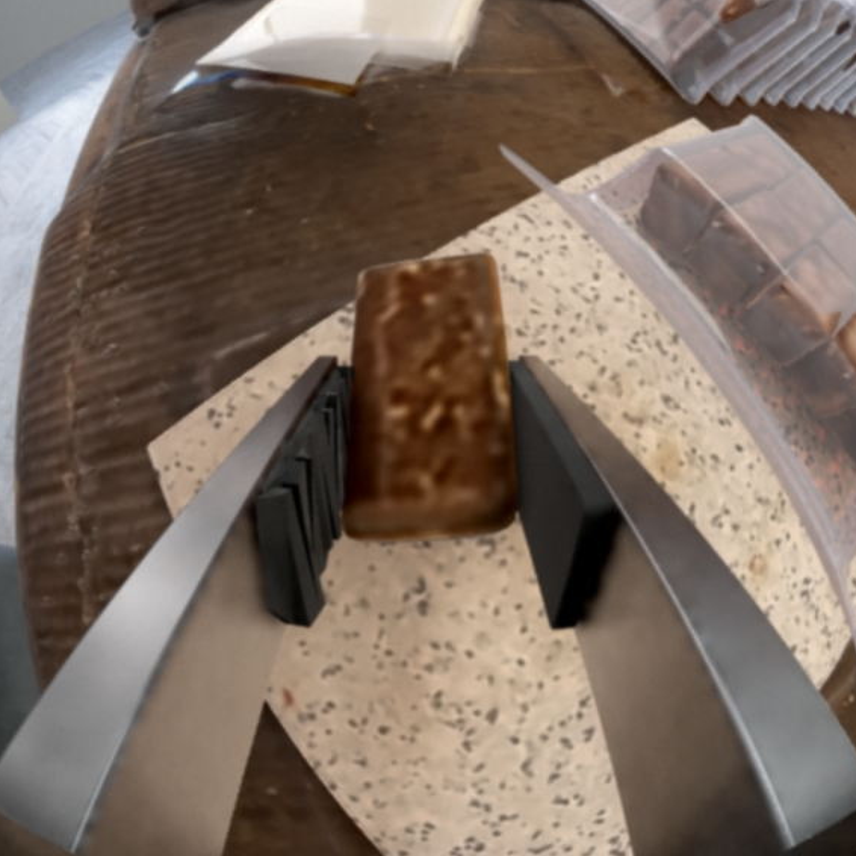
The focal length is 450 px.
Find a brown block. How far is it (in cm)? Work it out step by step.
Location: (425, 424)
Endpoints: (349, 402), (510, 394)
Size in pixels = √((510 - 349)² + (402 - 394)²) = 161 px
Real size ≈ 2.8 cm
Depth = focal length · real size / size in pixels = 450 · 2.8 / 161 = 7.8 cm
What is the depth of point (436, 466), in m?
0.07
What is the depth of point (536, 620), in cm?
10.7
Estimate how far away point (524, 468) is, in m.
0.07
